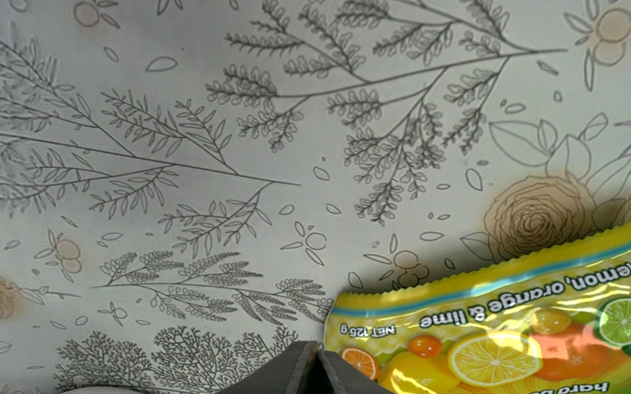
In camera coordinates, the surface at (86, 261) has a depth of 20.8 centimetres.
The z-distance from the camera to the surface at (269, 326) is 21.6 centimetres.
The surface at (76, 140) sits 18.6 centimetres from the camera.
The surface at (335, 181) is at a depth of 18.5 centimetres.
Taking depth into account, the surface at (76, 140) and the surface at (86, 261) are 5.5 centimetres apart.
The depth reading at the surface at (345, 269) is 20.1 centimetres.
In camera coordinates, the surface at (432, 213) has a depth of 18.8 centimetres.
